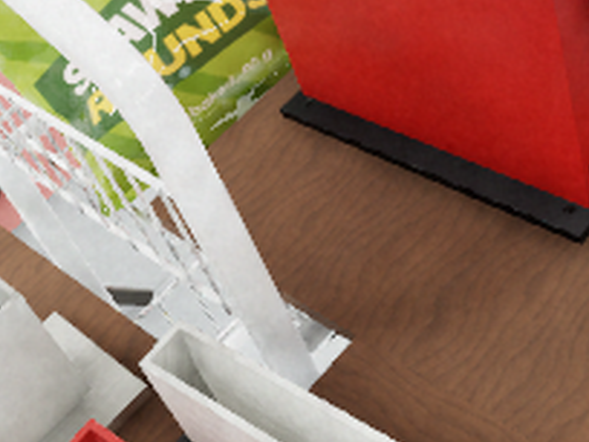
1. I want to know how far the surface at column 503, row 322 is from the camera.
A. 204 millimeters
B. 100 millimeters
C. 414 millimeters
C.
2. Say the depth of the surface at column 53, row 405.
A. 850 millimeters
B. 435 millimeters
B.
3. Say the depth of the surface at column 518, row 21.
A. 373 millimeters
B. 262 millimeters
A.
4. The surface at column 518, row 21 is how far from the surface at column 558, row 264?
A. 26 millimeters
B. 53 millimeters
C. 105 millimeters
C.
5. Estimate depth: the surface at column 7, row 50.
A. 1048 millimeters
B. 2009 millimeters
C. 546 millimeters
C.
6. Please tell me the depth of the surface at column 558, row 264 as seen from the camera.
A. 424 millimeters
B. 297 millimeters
A.
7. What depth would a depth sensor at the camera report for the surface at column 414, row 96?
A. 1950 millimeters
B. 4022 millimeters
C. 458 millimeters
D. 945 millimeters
C.
